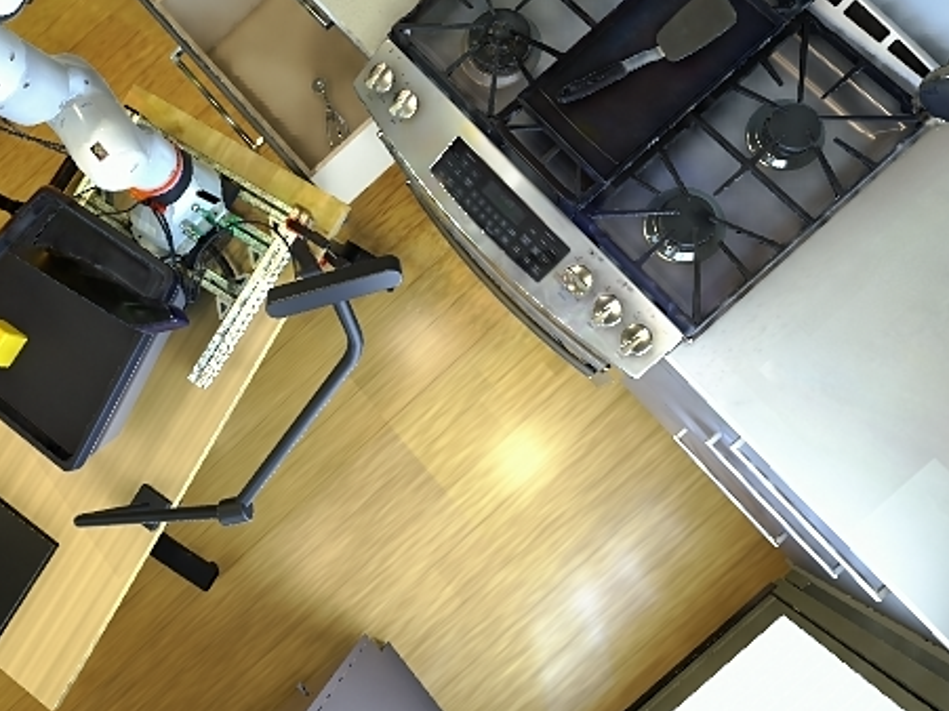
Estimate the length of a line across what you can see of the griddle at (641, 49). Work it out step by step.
True size ~ 22.0 cm
Edges: (609, 12), (693, 107)
Apparent size = sqrt((693 - 609)**2 + (107 - 12)**2) = 127 px
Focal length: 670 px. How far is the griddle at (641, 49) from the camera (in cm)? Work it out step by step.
Depth = focal length * true size / apparent size = 670 * 22.0 / 127 = 116.1 cm
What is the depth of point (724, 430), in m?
1.295
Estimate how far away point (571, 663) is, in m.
1.926
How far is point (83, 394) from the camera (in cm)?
127.3
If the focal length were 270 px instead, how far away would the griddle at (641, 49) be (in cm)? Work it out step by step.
Depth = focal length * true size / apparent size = 270 * 22.0 / 127 = 46.8 cm
